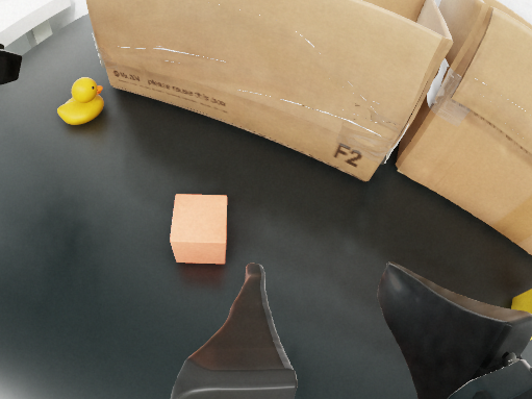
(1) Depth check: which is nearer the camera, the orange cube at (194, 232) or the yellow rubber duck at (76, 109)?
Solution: orange cube
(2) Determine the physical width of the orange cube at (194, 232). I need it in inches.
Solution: 1.3
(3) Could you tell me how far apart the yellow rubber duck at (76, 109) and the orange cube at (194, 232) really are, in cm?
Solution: 20.5
